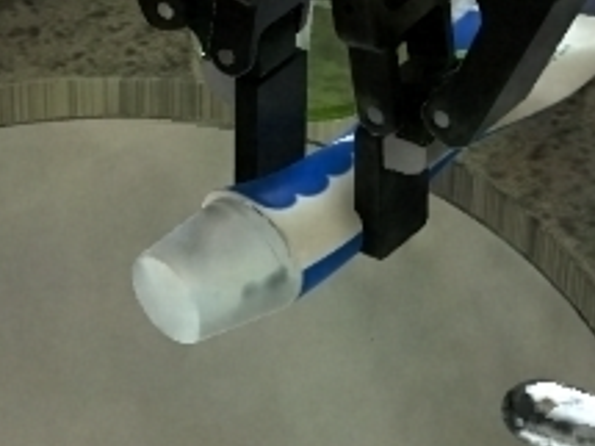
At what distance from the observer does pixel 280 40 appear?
0.821 metres

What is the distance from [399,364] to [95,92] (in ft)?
0.414

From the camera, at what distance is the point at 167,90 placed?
104.5 centimetres

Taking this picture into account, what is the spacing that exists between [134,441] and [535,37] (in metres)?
0.341

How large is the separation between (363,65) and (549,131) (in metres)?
0.248

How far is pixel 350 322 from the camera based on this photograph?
1.055 metres

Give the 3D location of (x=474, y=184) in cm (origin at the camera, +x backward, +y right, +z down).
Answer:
(-101.4, 5.3, -1.2)

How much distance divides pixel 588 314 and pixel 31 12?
0.678ft

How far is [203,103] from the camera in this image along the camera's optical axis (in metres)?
1.047

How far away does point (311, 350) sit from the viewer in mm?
1056

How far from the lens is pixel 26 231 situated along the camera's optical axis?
1055 millimetres

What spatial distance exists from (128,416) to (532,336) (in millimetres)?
132

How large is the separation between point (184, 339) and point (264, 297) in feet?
0.070

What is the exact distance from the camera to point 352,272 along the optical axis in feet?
3.452

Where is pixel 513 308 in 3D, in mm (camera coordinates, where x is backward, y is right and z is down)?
(-1025, 65, 26)

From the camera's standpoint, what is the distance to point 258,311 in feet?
2.641

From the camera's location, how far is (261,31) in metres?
0.810

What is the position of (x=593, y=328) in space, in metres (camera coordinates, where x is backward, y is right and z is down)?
(-0.990, 0.087, 0.031)
